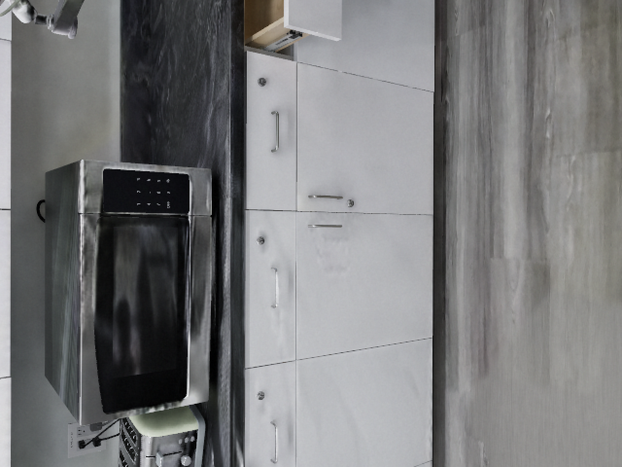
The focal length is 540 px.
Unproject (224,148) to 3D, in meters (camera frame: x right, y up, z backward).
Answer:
(-0.222, 0.219, -1.381)

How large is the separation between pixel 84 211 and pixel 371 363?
3.080 ft

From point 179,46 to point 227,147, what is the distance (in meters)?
0.480

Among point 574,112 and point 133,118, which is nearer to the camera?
point 574,112

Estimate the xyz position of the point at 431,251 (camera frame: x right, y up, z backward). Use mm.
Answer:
(402, -60, -1797)

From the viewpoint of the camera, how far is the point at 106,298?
1237 millimetres

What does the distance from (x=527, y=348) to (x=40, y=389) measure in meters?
1.506

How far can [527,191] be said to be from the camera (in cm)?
163.0

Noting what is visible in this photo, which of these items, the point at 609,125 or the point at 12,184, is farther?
the point at 12,184

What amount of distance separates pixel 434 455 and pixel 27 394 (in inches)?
54.36

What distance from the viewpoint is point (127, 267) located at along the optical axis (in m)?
1.262

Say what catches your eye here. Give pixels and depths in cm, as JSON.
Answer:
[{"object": "cabinet door", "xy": [360, 171], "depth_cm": 161.5}]

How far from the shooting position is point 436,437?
1922mm

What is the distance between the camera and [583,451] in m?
1.489

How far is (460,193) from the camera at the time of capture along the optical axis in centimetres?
183.6

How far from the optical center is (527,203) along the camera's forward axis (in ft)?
5.347

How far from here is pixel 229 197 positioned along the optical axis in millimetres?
1359

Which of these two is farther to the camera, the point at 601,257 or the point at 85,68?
the point at 85,68
